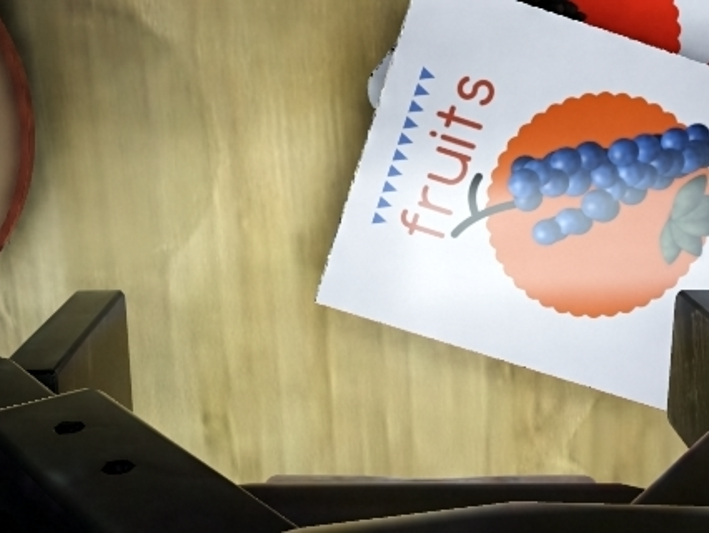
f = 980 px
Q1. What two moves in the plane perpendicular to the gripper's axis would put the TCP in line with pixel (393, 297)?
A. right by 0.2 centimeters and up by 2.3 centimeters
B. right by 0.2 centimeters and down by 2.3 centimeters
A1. B

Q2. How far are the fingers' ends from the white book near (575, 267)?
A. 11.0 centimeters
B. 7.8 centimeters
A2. A

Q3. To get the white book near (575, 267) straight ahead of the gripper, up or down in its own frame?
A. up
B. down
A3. B

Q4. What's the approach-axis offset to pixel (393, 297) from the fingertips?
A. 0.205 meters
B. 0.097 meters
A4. B

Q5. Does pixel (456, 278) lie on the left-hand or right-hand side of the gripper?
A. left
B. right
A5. B

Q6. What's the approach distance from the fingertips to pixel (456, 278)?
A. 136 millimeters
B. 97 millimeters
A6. B

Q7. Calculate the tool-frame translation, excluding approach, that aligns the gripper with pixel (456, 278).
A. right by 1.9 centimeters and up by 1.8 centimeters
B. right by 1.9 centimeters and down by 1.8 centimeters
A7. B

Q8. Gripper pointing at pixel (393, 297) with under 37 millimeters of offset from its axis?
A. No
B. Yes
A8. B

